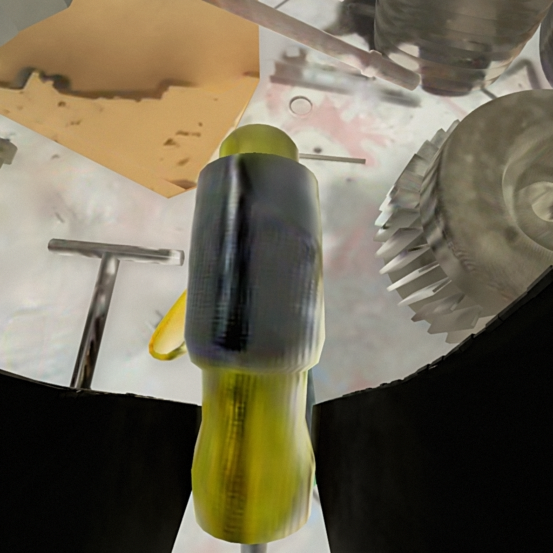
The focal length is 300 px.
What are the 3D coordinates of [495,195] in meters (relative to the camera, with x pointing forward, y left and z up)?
(0.127, -0.094, 0.035)

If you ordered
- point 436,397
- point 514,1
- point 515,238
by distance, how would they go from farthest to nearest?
point 514,1 → point 515,238 → point 436,397

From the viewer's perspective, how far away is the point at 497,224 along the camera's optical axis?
124 millimetres

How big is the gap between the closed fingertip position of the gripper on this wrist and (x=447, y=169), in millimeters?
123

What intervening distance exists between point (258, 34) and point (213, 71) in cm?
4.9

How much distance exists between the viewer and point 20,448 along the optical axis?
0.027 meters

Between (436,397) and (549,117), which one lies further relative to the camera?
(549,117)

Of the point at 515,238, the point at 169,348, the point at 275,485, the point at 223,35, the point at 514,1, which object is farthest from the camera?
the point at 223,35

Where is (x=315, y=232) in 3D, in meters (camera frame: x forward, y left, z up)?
(0.080, -0.010, 0.012)

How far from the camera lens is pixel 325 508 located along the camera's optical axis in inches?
2.55

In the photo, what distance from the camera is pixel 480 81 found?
0.214m

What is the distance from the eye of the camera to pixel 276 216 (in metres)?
0.073

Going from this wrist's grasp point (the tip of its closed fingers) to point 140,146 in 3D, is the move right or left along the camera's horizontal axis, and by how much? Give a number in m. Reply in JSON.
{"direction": "left", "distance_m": 0.088}

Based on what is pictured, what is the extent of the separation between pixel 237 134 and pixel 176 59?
195 mm

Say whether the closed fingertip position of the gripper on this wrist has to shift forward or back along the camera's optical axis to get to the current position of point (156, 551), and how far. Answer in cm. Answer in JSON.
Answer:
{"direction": "back", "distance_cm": 3.1}

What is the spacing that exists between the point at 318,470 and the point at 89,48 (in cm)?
30.8

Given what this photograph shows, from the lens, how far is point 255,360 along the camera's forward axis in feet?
0.218

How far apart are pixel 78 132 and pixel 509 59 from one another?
303mm

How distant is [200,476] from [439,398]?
0.211 feet

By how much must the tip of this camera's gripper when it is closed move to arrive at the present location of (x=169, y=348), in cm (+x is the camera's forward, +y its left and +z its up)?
(7.2, 5.1, -0.3)

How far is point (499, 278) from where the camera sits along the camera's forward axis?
0.118 m

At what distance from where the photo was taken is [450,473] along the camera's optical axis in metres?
0.023

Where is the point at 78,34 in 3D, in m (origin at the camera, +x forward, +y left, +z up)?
(0.228, 0.153, 0.186)

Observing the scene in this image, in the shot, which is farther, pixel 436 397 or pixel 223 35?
pixel 223 35

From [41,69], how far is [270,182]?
260 millimetres

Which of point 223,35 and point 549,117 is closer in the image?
point 549,117

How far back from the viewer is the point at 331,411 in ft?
0.192
